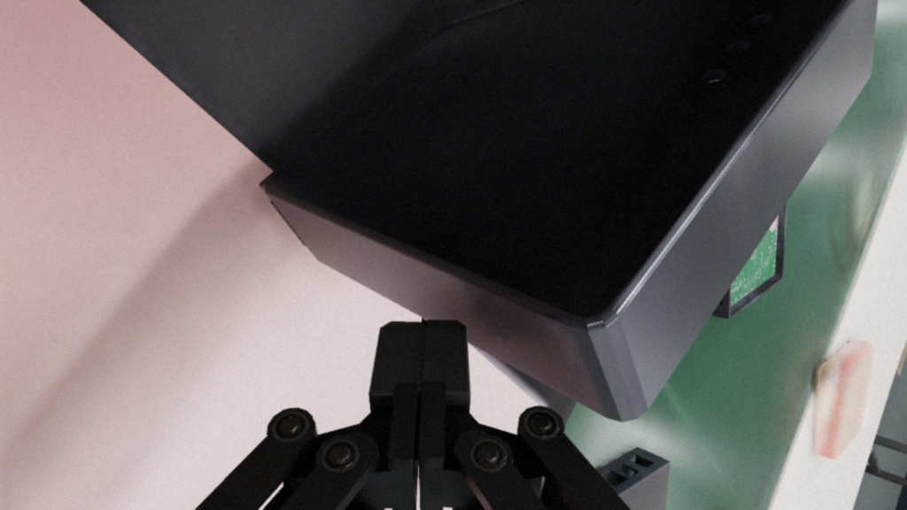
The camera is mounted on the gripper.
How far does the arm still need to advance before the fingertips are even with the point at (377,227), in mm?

Roughly 12 mm

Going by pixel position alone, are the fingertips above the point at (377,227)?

No

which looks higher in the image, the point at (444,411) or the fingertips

The fingertips

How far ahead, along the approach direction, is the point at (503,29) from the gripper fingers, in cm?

Roughly 8.4 cm

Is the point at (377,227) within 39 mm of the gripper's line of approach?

Yes

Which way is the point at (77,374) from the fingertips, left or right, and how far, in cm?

9.3 cm to the left

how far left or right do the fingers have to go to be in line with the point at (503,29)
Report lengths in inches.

0.8 in to the right

